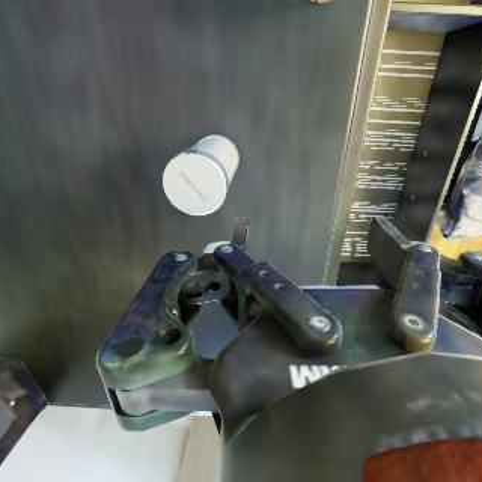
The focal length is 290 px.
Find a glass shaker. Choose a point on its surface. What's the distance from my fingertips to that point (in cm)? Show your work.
Where the fingertips would meet: at (307, 227), depth ≈ 17.6 cm
Glass shaker: at (216, 145), depth ≈ 22.9 cm
Forward = object depth − fingertip depth = 22.9 − 17.6 = 5.3 cm
Right of the fingertips ≈ -6.3 cm
Down from the fingertips ≈ -6.8 cm
Distance = √(forward² + right² + down²) = √(5.3² + (-6.3)² + (-6.8)²) = 10.7 cm
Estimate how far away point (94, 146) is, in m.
0.281
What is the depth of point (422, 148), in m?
0.616
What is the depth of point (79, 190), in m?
0.303
